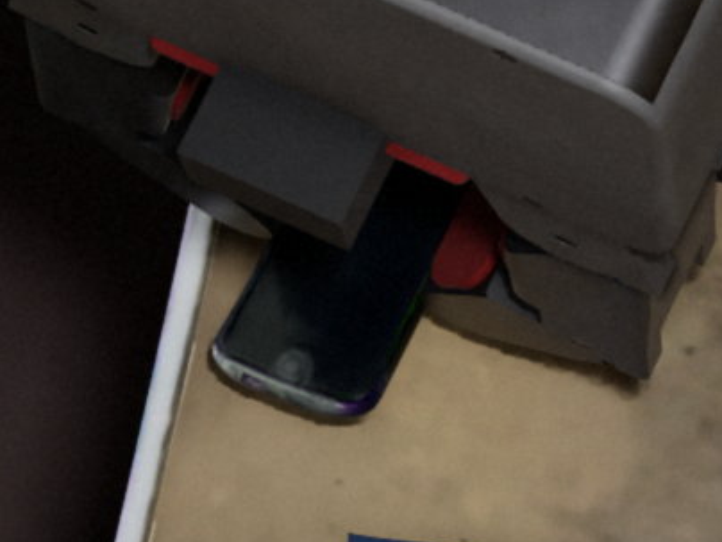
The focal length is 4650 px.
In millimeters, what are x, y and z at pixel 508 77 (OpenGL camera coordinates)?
(29, 38, -922)

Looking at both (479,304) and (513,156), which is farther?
(479,304)

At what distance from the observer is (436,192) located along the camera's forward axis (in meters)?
1.192

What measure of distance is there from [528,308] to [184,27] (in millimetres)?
166

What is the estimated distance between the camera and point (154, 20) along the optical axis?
3.328 ft

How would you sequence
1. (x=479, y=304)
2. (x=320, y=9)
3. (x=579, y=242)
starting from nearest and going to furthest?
(x=320, y=9) < (x=579, y=242) < (x=479, y=304)

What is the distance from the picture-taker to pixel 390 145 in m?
1.020

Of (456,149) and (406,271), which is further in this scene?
(406,271)

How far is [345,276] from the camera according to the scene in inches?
46.68

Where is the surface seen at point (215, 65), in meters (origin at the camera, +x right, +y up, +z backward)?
(-0.032, 0.046, -1.028)

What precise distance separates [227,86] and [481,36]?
124mm

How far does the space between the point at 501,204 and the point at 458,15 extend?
133 millimetres

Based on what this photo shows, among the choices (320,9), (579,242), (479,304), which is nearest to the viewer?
(320,9)

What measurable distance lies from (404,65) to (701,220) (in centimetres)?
16.6

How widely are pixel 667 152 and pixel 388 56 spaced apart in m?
0.063

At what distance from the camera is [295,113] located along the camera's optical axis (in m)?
1.015

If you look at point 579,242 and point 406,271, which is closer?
point 579,242

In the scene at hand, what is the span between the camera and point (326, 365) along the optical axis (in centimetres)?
117.6

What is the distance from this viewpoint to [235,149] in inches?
39.93

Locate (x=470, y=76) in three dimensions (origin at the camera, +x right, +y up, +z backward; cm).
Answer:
(2.2, 3.9, -93.4)

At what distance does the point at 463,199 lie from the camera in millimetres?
1171

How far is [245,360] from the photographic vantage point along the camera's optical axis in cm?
117.9

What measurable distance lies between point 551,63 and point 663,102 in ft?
0.077
